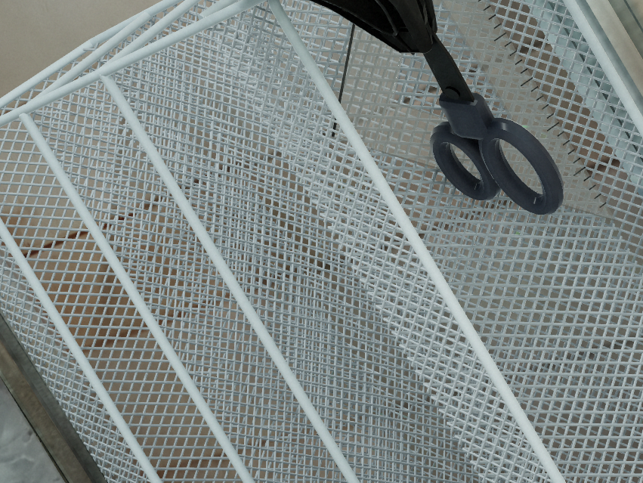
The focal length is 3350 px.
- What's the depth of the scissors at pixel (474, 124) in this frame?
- 1.2 meters from the camera.
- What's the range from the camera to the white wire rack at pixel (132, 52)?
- Roughly 1.3 meters.
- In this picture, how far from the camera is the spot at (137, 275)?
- About 1.3 meters.
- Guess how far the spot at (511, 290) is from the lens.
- 1.4 meters or so.
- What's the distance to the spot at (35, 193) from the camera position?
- 1.6 meters from the camera.
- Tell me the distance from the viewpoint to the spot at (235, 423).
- 1.4 meters.
